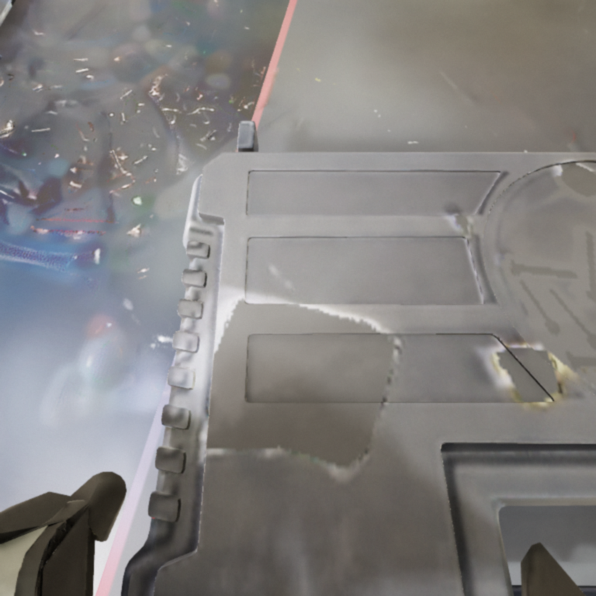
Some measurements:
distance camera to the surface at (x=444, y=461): 8.6 centimetres
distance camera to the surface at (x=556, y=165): 12.2 centimetres
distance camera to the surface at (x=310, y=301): 10.0 centimetres
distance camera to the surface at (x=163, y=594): 7.2 centimetres
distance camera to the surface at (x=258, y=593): 7.3 centimetres
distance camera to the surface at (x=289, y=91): 21.3 centimetres
